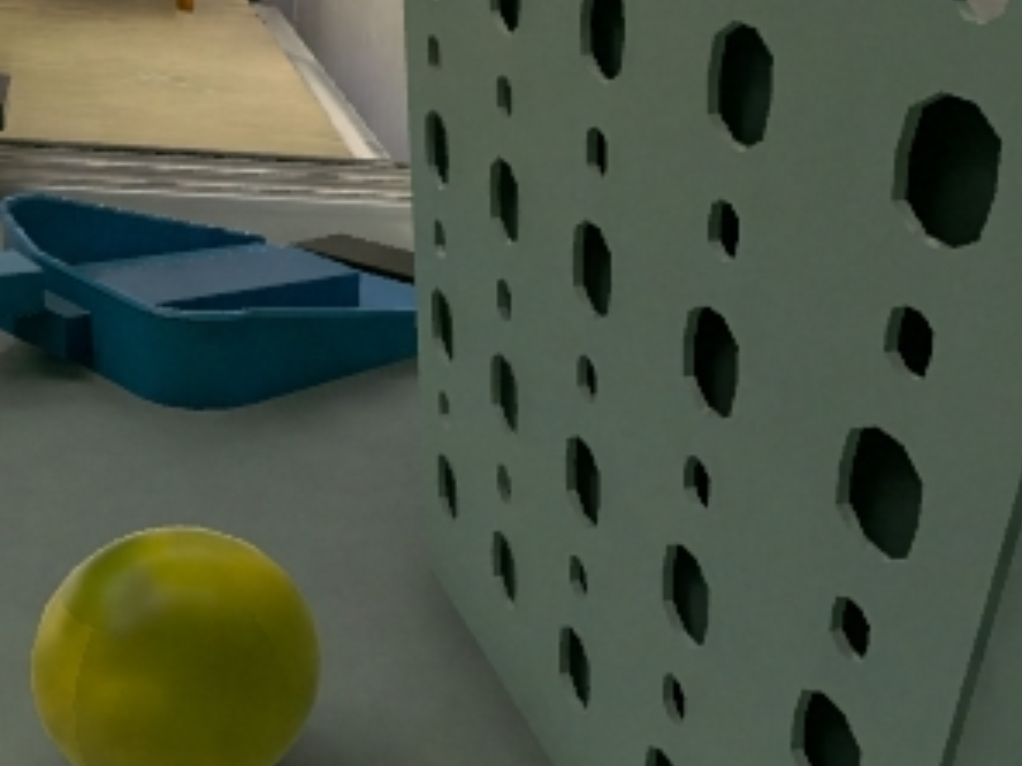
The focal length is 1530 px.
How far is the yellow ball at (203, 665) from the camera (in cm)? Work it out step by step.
True size: about 4.2 cm
Edge pixels: (31, 665), (320, 665)
Size in pixels = 320 - 31 = 289 px
Distance from the camera = focal length * true size / size in pixels = 1530 * 4.2 / 289 = 22.2 cm
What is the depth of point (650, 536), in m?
0.212
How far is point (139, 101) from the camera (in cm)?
79.2
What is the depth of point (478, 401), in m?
0.281
